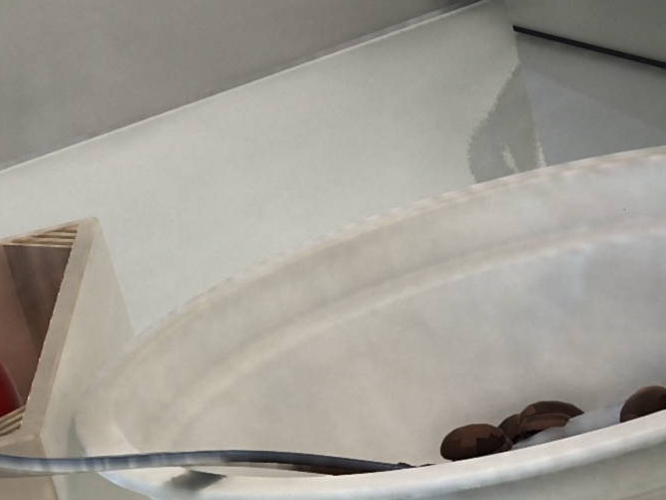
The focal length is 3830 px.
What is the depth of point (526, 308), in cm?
68.5
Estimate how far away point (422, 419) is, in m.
0.682
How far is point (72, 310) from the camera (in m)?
0.663
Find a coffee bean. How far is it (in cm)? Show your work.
Location: (471, 438)
Edges: (440, 447), (505, 435)
Apparent span = √((505 − 440)² + (447 − 435)²) = 66 px
Real span ≈ 1.2 cm
Distance from the camera = focal length × real span / apparent span = 3830 × 1.2 / 66 = 69.6 cm
